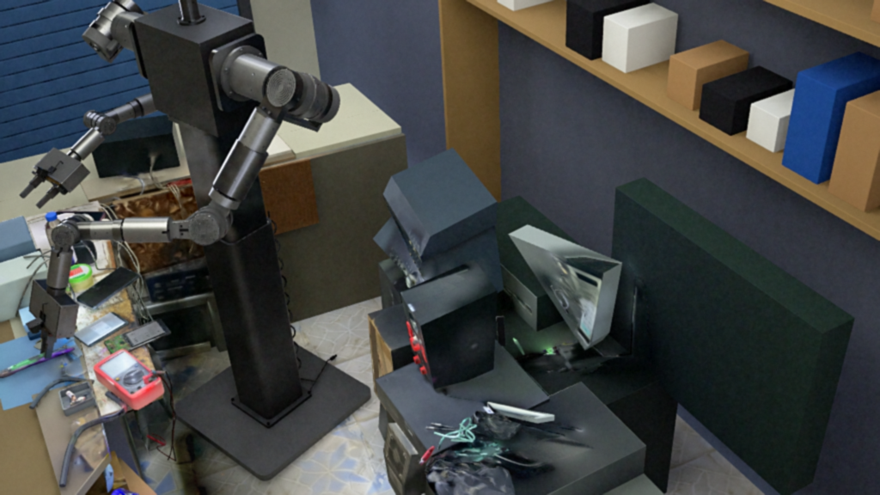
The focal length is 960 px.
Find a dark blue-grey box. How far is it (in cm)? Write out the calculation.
Location: (440, 223)
Endpoints: (398, 223), (480, 181)
Size in pixels = √((480 − 398)² + (223 − 181)²) = 92 px
True size ≈ 25.3 cm
Distance = focal length × true size ÷ size in pixels = 960 × 25.3 ÷ 92 = 264.0 cm
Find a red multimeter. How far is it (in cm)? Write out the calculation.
Location: (143, 392)
Endpoints: (116, 395), (141, 363)
Size in pixels = √((141 − 116)² + (395 − 363)²) = 41 px
True size ≈ 9.2 cm
Distance = focal length × true size ÷ size in pixels = 960 × 9.2 ÷ 41 = 215.4 cm
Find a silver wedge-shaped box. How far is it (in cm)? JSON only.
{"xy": [595, 287], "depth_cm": 247.9}
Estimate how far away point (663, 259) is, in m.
2.313
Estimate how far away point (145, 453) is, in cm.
305.1
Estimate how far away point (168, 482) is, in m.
2.947
